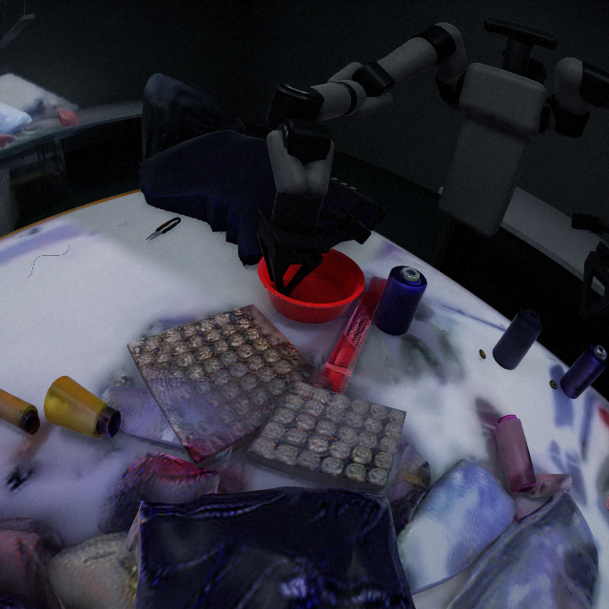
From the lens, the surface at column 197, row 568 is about 15.8 centimeters away.
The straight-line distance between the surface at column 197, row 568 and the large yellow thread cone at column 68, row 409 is 19.3 centimeters.
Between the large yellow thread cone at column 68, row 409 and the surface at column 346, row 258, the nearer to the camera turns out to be the large yellow thread cone at column 68, row 409.
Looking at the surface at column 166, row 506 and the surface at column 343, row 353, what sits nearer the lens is the surface at column 166, row 506.
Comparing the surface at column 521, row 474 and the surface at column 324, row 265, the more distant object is the surface at column 324, row 265.
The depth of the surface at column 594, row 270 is 27.3 centimeters.
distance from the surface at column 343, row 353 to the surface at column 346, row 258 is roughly 16.4 centimeters
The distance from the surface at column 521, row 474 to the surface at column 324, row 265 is 41.9 centimeters.
